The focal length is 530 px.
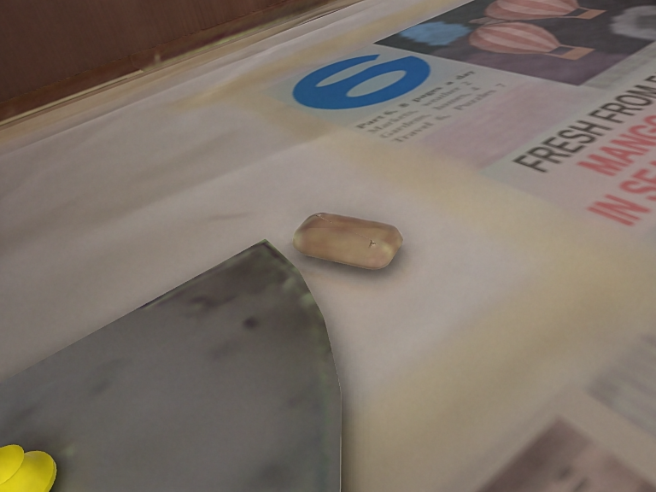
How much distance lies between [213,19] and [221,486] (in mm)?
332

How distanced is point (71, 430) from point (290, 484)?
2.08 inches

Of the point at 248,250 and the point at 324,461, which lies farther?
the point at 248,250

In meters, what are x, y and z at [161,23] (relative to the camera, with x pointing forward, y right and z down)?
(0.336, -0.106, -0.141)

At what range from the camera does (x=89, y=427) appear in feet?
0.363

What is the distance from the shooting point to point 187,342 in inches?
5.00

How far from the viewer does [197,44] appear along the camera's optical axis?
350 millimetres

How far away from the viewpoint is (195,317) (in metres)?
0.135

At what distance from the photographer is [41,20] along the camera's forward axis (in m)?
0.298

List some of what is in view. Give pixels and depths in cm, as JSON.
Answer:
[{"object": "small brown chunk", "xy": [377, 249], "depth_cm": 13.6}]

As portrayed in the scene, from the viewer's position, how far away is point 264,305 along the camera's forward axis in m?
0.133

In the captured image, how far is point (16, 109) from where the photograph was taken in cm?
30.4

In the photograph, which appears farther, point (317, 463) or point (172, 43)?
point (172, 43)

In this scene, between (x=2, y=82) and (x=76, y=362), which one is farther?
(x=2, y=82)

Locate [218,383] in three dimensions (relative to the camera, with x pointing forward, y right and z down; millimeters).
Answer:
(113, -24, 29)

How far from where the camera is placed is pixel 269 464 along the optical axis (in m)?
0.093

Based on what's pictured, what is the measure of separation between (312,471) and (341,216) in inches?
3.08
